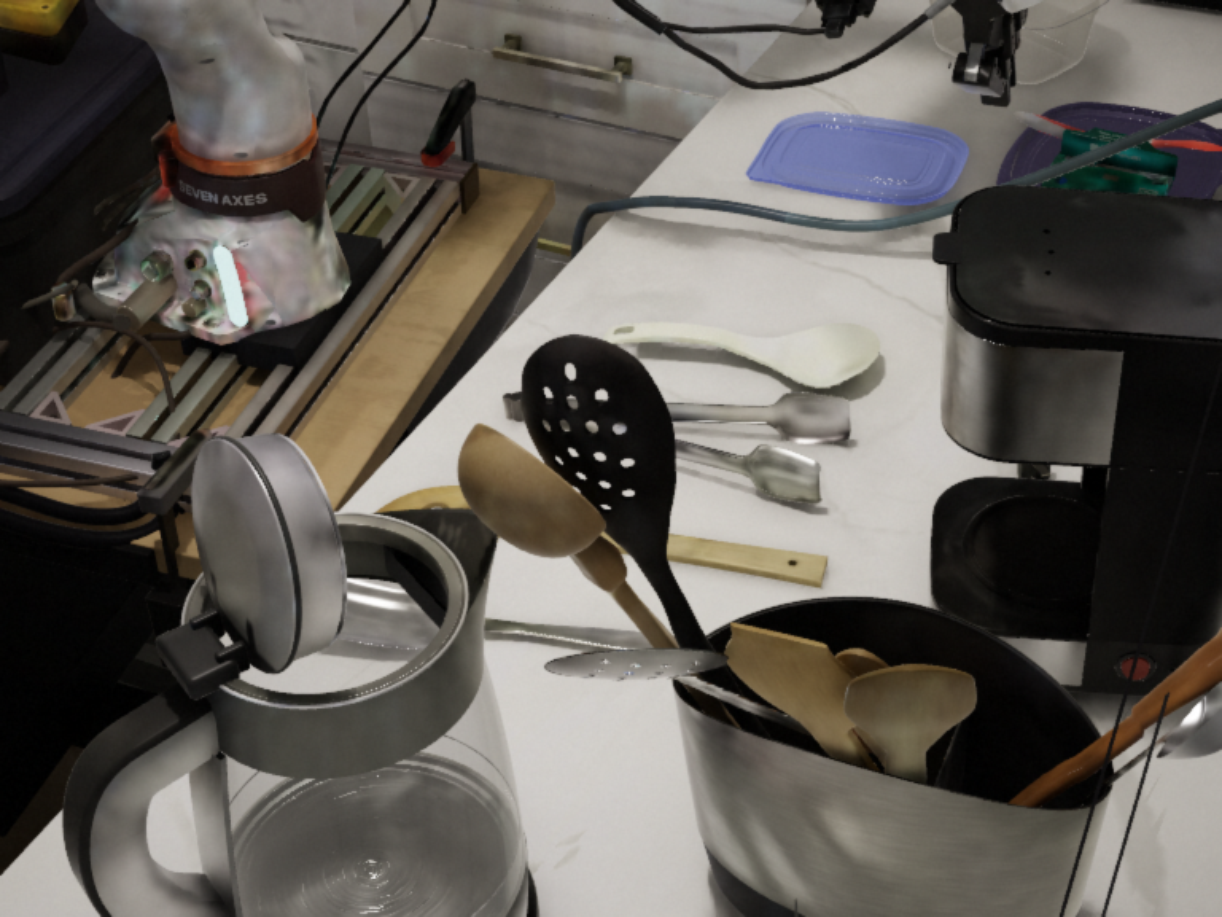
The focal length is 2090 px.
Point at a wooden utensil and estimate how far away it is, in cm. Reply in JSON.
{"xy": [896, 718], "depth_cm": 87.6}
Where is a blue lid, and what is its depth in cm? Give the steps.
Pixel: (918, 152)
Endpoints: (763, 143), (960, 172)
Size in pixels = sqrt((960 - 763)^2 + (172 - 143)^2) = 199 px
True size ≈ 16.1 cm
Depth = focal length * true size / size in pixels = 2090 * 16.1 / 199 = 169.1 cm
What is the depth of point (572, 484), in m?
0.928
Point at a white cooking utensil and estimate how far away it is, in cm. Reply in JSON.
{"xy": [817, 357], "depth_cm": 147.4}
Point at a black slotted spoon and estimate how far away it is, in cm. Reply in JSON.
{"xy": [594, 355], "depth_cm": 90.2}
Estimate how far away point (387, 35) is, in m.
2.286
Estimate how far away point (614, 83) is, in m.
2.180
